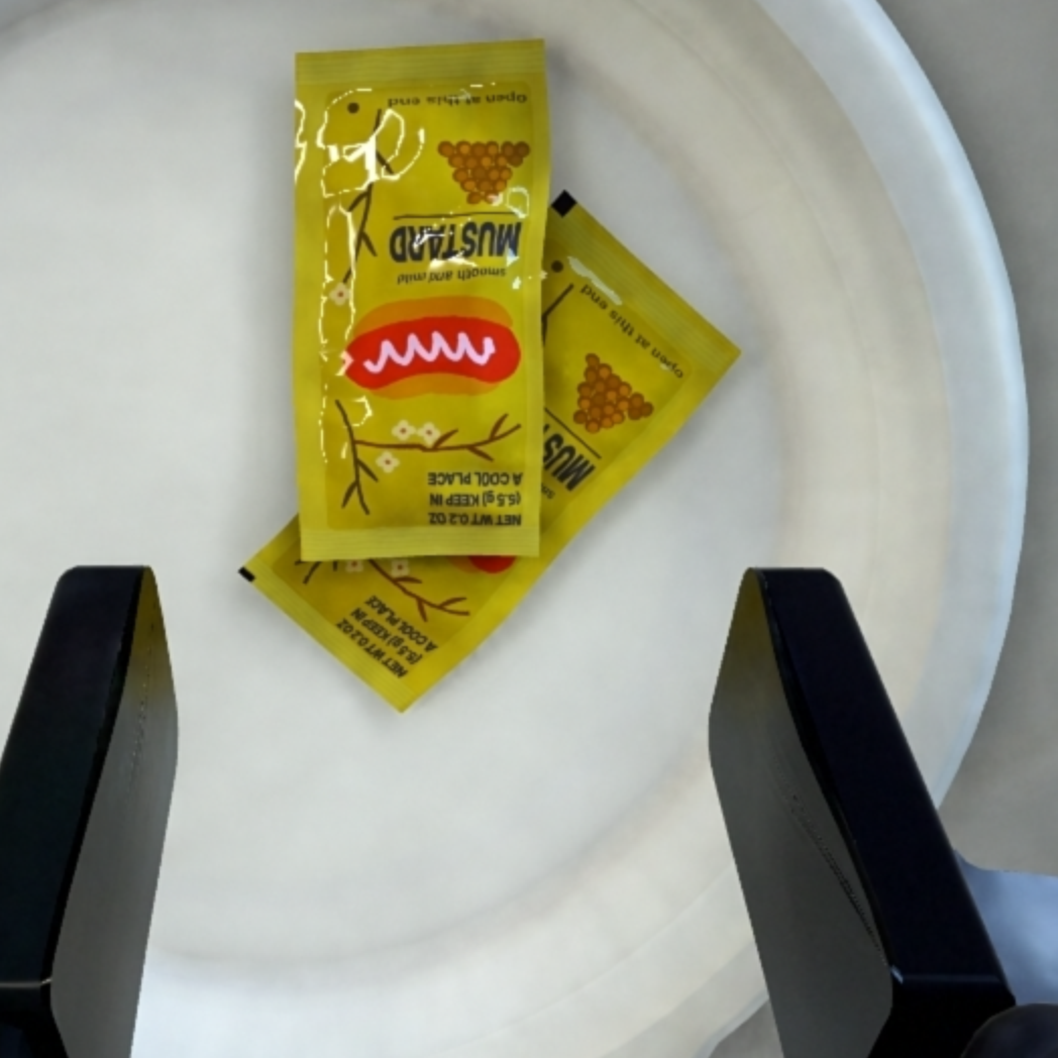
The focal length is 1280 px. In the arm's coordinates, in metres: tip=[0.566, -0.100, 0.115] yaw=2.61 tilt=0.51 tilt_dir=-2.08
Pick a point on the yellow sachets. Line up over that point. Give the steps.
Yellow sachets: at (374, 178)
Where the gripper would land: (422, 478)
Gap right in the picture ≈ -0.007 m
Gap up in the picture ≈ 0.046 m
Picture right, in the arm's axes = (cos(yaw), sin(yaw)) = (cos(2.61), sin(2.61)) = (-0.862, 0.507)
Picture up, in the arm's axes = (-sin(yaw), cos(yaw)) = (-0.507, -0.862)
Move = gap right * picture right + gap up * picture up = -0.007 * (-0.862, 0.507) + 0.046 * (-0.507, -0.862) = (-0.017, -0.043) m
New position = tip + move = (0.566, -0.100) + (-0.017, -0.043) = (0.549, -0.143) m
Length of the move = sqrt((-0.017)^2 + (-0.043)^2) = 0.046 m
Lined up before moving (within 0.02 m)? 0.046 >= 0.02, so no
